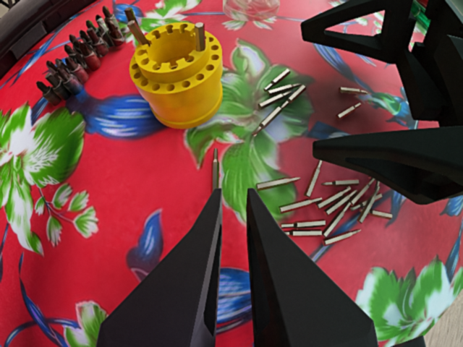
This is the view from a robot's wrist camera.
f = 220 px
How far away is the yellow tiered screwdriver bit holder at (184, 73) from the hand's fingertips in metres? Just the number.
0.063
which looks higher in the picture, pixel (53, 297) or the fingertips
the fingertips
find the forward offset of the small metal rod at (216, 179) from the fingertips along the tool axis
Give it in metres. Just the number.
0.021
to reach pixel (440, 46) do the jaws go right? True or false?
true
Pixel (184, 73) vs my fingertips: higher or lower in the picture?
higher
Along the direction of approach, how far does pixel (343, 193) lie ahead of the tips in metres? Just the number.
0.015
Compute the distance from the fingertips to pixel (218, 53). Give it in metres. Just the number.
0.073
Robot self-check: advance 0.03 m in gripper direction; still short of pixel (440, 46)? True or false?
false
